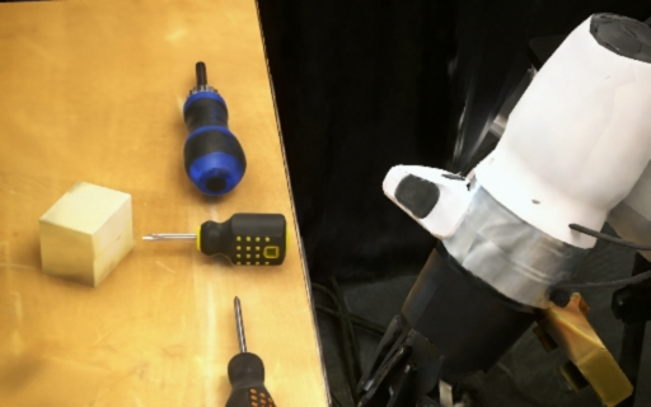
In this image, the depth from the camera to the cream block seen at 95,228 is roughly 1.28 meters.
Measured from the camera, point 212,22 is 1.61 meters away.
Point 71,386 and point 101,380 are 0.02 meters apart.
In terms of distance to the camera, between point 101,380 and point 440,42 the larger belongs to point 440,42.
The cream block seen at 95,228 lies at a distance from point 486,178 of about 0.26 meters.
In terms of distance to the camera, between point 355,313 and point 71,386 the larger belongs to point 355,313.
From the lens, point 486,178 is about 1.20 meters away.
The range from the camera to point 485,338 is 1.21 meters.
